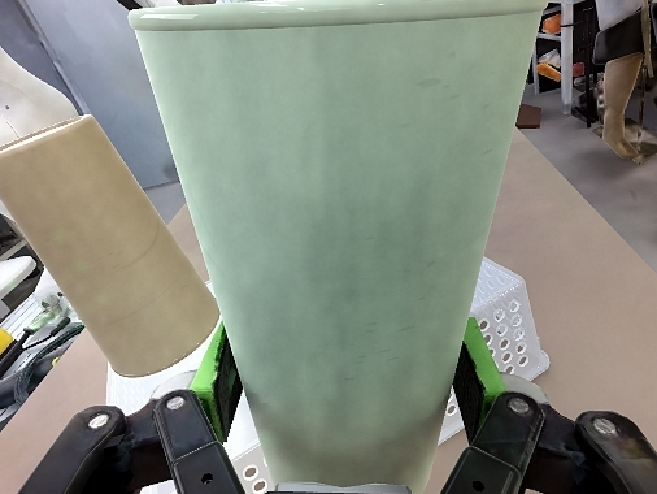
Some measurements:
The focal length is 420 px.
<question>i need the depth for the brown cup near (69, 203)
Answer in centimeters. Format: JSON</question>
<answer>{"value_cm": 23.6}</answer>
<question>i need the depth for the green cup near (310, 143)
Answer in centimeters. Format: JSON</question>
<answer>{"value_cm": 6.9}</answer>
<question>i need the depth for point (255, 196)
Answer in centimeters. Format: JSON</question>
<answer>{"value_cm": 7.8}</answer>
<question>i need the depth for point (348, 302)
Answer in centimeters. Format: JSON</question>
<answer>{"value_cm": 8.8}</answer>
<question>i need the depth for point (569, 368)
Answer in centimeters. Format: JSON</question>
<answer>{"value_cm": 28.7}</answer>
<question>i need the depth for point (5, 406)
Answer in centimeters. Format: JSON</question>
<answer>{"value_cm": 68.8}</answer>
